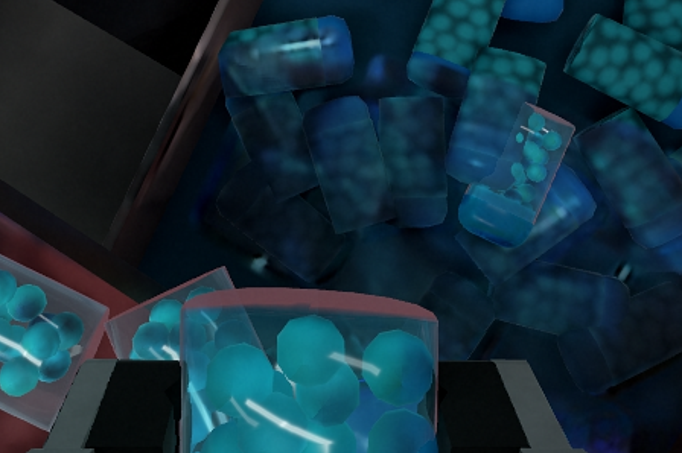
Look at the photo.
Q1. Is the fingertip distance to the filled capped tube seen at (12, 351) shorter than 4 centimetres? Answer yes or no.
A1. no

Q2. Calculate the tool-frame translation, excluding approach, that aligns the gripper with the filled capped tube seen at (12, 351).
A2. left by 7.1 centimetres, down by 3.4 centimetres

